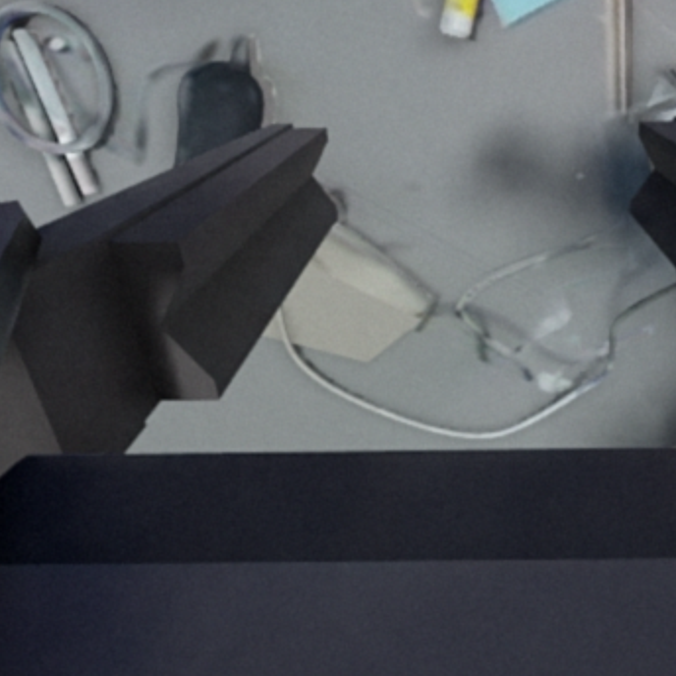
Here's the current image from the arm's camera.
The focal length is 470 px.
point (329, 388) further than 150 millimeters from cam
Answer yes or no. Yes
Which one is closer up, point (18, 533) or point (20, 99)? Point (18, 533)
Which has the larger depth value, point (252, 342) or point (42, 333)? Point (252, 342)
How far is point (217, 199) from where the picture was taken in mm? 64 millimeters
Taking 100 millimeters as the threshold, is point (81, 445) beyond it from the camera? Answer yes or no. No
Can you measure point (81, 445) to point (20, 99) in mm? 347 millimeters
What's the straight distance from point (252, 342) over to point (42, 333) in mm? 26 millimeters
